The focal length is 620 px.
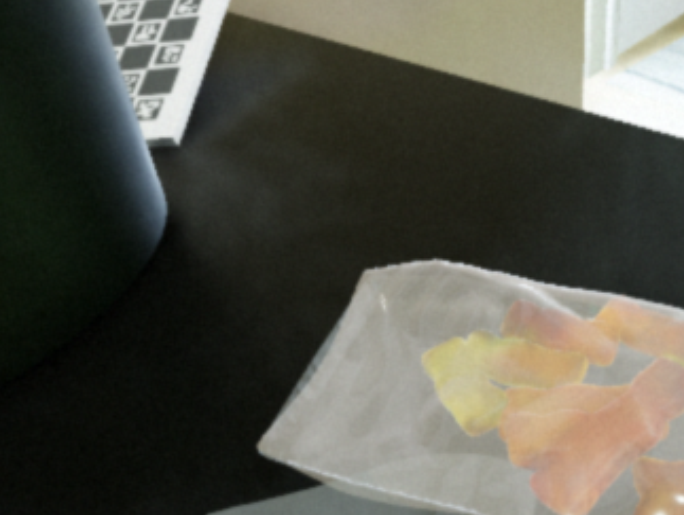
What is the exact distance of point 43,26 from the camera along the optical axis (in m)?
0.199

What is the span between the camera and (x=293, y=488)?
0.509 feet

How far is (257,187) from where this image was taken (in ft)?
0.924

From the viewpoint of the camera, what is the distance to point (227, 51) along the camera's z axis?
430 mm

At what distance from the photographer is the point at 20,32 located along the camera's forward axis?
19.1 centimetres

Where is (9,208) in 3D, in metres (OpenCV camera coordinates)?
(-0.089, -0.012, 0.197)

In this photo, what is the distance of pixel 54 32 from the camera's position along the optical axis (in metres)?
0.203

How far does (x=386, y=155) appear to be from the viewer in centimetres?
27.7

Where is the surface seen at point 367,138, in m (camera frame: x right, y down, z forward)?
(0.017, -0.053, 0.293)

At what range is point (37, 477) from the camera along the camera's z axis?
0.599 ft

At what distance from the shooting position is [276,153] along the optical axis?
303mm
